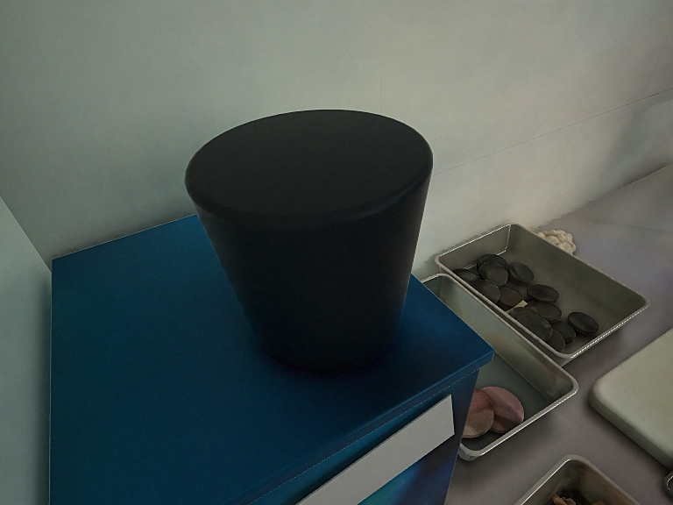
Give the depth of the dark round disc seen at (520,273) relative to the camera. 0.714 metres.
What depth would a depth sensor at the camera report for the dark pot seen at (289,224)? 0.173 metres.
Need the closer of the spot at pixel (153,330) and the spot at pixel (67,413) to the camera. The spot at pixel (67,413).
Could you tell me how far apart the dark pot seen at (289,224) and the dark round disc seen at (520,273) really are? 0.643 metres.
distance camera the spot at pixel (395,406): 0.244 metres.
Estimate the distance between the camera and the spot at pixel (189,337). 0.295 metres.
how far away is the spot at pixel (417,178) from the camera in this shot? 0.193 metres.
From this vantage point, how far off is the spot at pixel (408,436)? 0.268 metres.
